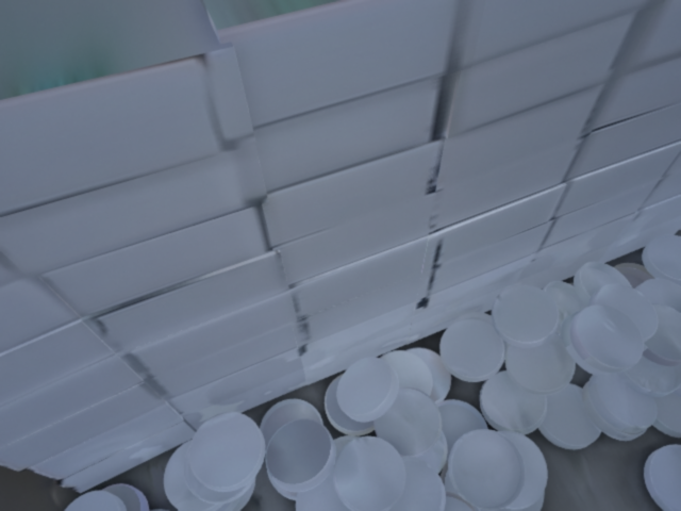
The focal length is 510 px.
- Need depth of the loose round lid at x=566, y=324 from the camera.
- 40.0 centimeters or so.
- How big is the depth gap between the spot at pixel x=99, y=470 and the spot at pixel x=0, y=184?
- Approximately 21.4 centimeters.
- What's the distance to the spot at pixel x=404, y=277 from the camera position?
- 34.6 centimeters or so.
- Can you measure the spot at pixel x=0, y=184 to the loose round lid at x=566, y=324?
- Just about 38.0 centimeters.
- For this image, determine the depth of the spot at pixel x=499, y=364.
- 40.5 centimeters from the camera.
- Guess how far the spot at pixel x=447, y=40 is from the lens.
- Estimated at 19.5 centimeters.
- Please determine whether the spot at pixel x=329, y=242 is closer to the camera than the spot at pixel x=358, y=161. True or false?
- false
- how far away is the spot at pixel x=447, y=40 from the spot at pixel x=358, y=161
- Somewhere around 6.5 centimeters.
